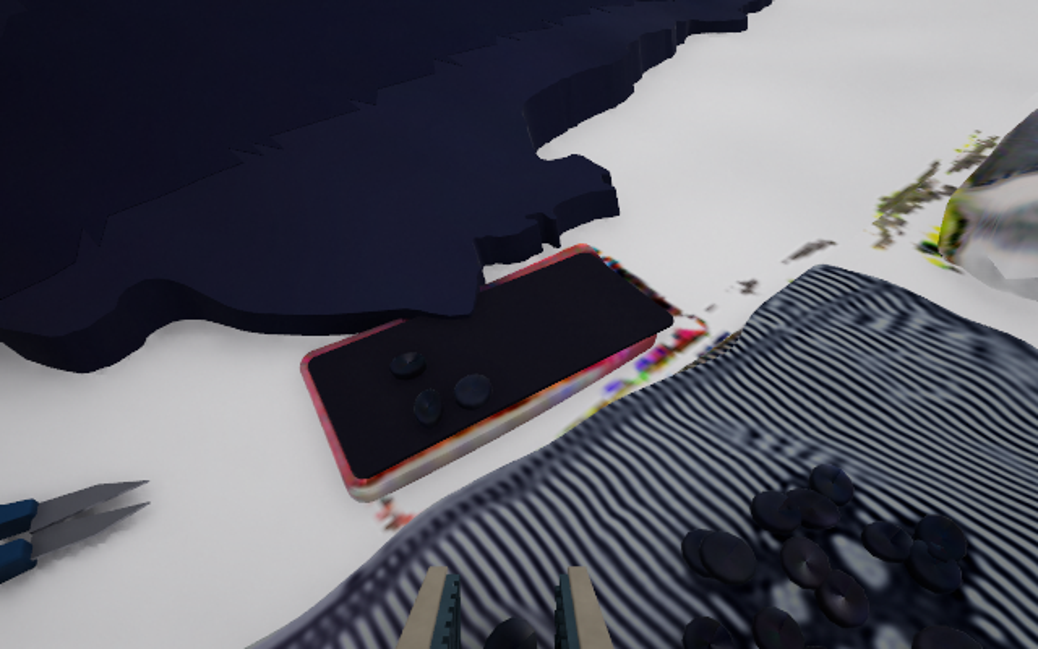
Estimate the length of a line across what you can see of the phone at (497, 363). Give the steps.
Real size ~ 15.2 cm
Opposite edges: (324, 433), (653, 301)
Size in pixels = sqrt((653 - 324)**2 + (433 - 301)**2) = 354 px
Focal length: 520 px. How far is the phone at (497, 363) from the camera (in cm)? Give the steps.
Depth = focal length * real size / size in pixels = 520 * 15.2 / 354 = 22.3 cm
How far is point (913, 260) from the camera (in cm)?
28.0
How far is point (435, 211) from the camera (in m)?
0.274
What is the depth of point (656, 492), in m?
0.179
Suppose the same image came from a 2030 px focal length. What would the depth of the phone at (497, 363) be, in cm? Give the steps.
Depth = focal length * real size / size in pixels = 2030 * 15.2 / 354 = 87.2 cm
